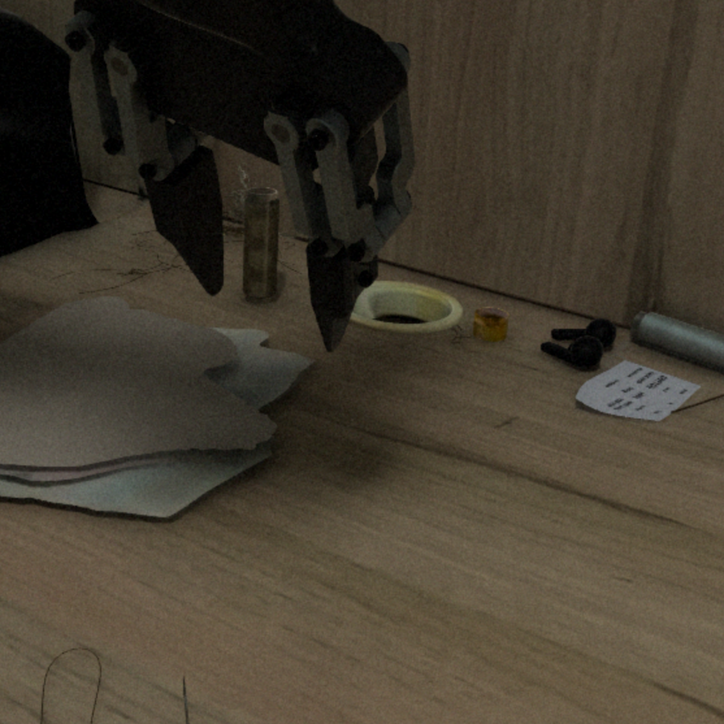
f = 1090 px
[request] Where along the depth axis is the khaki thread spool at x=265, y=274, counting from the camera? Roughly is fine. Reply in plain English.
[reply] The khaki thread spool at x=265, y=274 sits about 23 inches away.
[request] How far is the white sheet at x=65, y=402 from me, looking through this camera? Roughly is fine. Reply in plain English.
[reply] 17 inches or so.
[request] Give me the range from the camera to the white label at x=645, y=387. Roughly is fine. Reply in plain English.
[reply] I'd say 21 inches.
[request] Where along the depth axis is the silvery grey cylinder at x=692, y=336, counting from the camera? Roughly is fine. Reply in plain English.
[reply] Roughly 22 inches.
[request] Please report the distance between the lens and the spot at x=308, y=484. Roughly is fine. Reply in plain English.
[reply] The depth is 17 inches.
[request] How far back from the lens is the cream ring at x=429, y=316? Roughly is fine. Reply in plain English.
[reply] The cream ring at x=429, y=316 sits about 25 inches away.
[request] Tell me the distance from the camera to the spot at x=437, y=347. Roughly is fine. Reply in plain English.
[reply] Around 22 inches.
